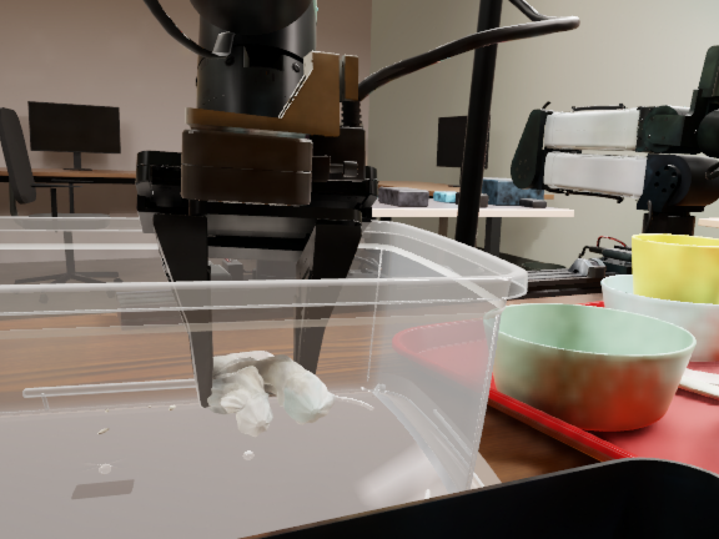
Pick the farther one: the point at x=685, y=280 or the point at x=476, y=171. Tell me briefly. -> The point at x=476, y=171 is farther.
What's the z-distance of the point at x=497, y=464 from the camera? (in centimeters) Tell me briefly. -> Looks like 31.2 centimetres.
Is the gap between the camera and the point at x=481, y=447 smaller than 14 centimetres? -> No.
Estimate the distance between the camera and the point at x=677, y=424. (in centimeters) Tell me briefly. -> The depth is 35.0 centimetres.
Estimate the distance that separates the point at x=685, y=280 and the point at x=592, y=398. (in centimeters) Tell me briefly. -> About 18.9 centimetres apart.
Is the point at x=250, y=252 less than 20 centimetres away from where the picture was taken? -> No.
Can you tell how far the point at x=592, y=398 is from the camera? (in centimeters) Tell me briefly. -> Roughly 32.2 centimetres.
